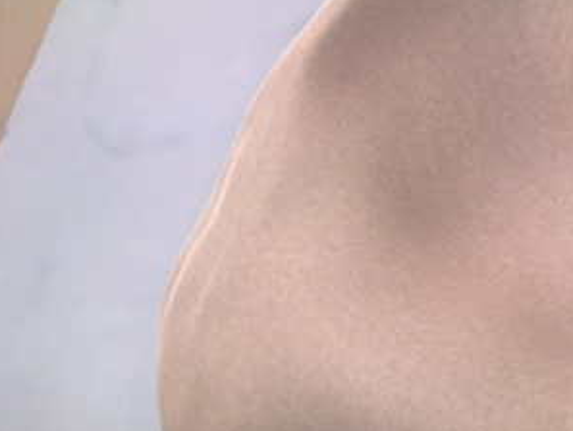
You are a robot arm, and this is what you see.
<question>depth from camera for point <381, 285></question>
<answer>Approximately 23.9 centimeters.</answer>
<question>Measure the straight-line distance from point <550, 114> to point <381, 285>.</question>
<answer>Approximately 6.6 centimeters.</answer>
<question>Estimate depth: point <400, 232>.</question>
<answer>Approximately 25.5 centimeters.</answer>
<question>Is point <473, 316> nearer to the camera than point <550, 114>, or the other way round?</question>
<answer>Point <473, 316>.</answer>
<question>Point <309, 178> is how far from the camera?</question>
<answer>Approximately 25.7 centimeters.</answer>
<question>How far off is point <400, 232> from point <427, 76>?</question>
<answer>Approximately 4.3 centimeters.</answer>
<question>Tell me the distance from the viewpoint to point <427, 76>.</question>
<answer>Approximately 27.9 centimeters.</answer>
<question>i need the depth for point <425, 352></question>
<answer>Approximately 22.4 centimeters.</answer>
